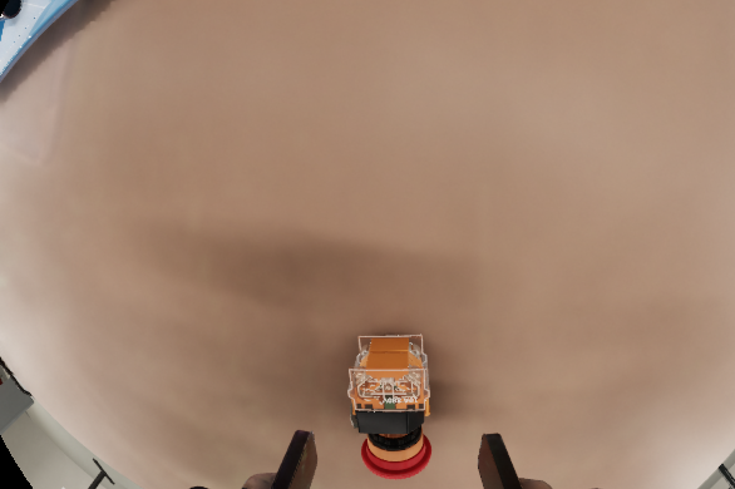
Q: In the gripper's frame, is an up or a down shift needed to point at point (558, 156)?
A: Up
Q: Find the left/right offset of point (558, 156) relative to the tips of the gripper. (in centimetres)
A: Right by 6.9 centimetres
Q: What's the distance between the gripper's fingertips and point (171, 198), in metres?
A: About 0.163 metres
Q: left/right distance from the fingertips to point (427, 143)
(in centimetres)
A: Right by 1.0 centimetres
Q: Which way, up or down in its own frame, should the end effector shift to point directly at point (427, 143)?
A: Up
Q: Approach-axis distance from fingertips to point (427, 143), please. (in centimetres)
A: About 1.4 centimetres
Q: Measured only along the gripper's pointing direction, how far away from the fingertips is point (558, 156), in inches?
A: About 0.5 inches
